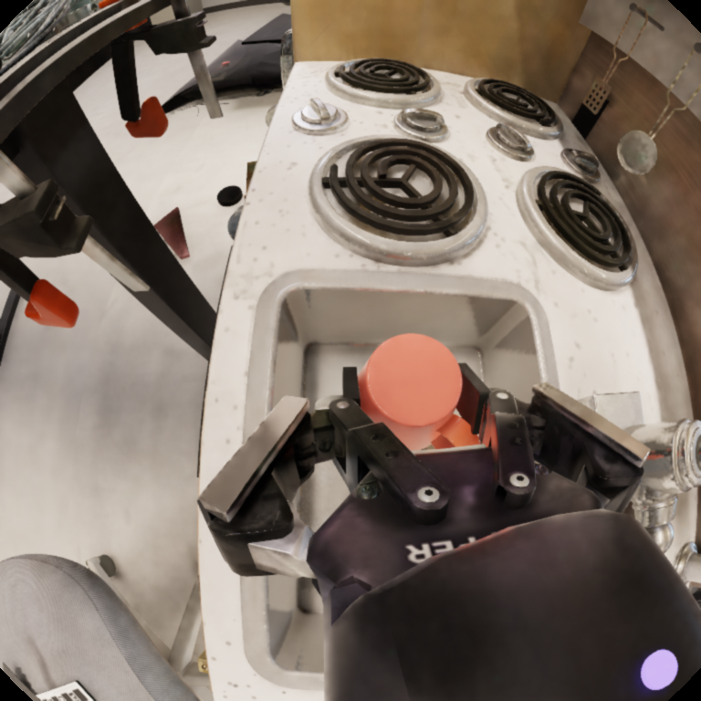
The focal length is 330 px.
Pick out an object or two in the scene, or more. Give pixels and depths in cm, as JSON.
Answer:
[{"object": "hob knob", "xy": [509, 138], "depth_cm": 24.3}, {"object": "hanging utensil", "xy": [632, 151], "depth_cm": 17.4}, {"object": "stove knob", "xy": [324, 113], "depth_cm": 23.0}, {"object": "hanging spatula", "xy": [602, 85], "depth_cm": 17.8}]

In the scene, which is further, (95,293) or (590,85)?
(95,293)

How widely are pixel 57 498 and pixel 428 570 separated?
1.08 meters

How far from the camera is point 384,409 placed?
137mm

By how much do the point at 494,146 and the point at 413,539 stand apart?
12.90 inches

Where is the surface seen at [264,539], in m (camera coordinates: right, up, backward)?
(-0.021, -0.047, -0.070)

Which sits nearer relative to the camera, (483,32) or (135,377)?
(483,32)

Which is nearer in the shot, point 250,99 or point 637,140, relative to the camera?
point 637,140

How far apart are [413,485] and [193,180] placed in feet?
4.06

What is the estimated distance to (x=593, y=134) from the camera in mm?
269

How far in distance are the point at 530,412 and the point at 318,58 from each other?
18.43 inches

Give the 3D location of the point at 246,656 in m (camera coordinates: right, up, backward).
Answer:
(-0.057, -0.168, -0.116)

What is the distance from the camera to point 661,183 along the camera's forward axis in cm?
18.8

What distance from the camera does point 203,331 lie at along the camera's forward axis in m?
0.56

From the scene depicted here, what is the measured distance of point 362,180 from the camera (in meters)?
0.20

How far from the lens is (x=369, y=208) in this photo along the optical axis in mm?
196

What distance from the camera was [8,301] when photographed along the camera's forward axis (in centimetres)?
74.3

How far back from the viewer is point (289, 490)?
0.10 m
